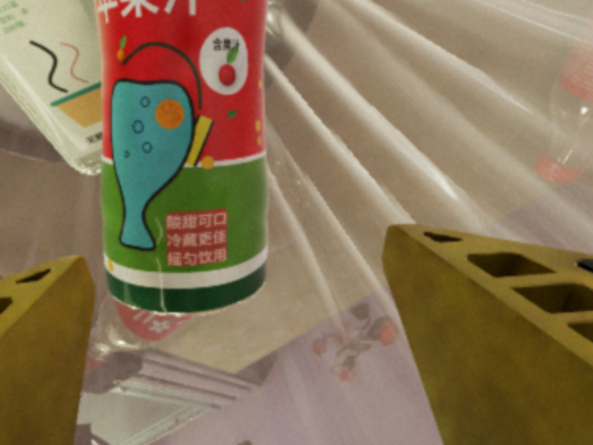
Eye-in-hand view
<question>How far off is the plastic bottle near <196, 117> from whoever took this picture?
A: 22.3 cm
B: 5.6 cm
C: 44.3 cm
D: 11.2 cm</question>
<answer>D</answer>
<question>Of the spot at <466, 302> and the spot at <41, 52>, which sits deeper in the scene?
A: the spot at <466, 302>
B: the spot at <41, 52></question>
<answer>B</answer>
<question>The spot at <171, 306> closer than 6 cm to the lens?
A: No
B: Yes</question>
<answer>A</answer>
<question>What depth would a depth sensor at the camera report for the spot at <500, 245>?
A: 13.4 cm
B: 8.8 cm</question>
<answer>B</answer>
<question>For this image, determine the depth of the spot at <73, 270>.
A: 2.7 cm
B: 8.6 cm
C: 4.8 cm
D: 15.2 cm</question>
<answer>B</answer>
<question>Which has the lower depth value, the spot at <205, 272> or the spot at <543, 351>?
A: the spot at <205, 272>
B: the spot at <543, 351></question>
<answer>B</answer>
